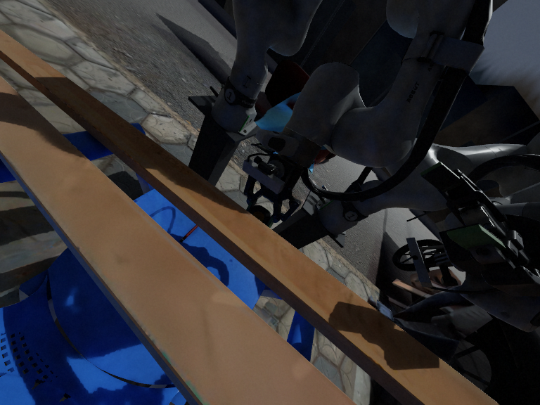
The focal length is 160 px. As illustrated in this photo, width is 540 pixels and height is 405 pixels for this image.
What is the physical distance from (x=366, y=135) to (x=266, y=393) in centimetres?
29.7

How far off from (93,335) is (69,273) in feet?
0.381

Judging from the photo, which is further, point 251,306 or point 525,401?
point 525,401

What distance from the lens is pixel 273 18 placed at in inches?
15.66

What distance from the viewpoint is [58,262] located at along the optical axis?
0.288 m

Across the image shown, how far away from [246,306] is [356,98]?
0.370 metres

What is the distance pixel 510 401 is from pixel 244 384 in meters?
1.611

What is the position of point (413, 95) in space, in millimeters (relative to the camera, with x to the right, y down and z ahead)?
(197, -147, 223)

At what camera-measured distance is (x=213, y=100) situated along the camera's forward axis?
69.2 centimetres

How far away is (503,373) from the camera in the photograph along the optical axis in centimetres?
83.7

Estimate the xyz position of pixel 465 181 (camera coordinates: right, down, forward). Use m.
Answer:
(0.252, -0.028, 0.209)

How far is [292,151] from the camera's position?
304 mm

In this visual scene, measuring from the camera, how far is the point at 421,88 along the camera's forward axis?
8.73 inches

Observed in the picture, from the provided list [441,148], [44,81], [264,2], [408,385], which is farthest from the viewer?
[441,148]

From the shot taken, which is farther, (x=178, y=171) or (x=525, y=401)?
(x=525, y=401)

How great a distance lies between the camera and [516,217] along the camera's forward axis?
202mm

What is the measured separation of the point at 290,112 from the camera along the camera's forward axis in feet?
6.585
